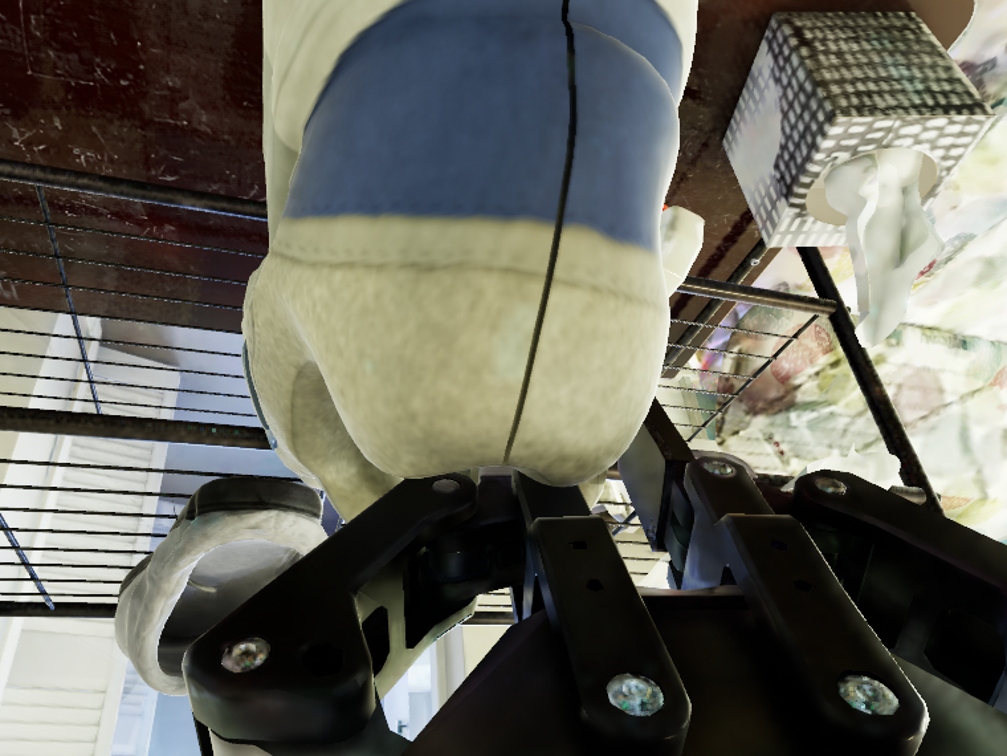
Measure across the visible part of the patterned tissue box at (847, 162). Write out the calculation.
Real span ≈ 16.3 cm
Edges: (732, 118), (935, 197)
Span in pixels = √((935 − 732)² + (197 − 118)²) = 218 px
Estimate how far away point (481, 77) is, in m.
0.102
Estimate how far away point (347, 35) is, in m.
0.114
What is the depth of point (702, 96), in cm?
56.7
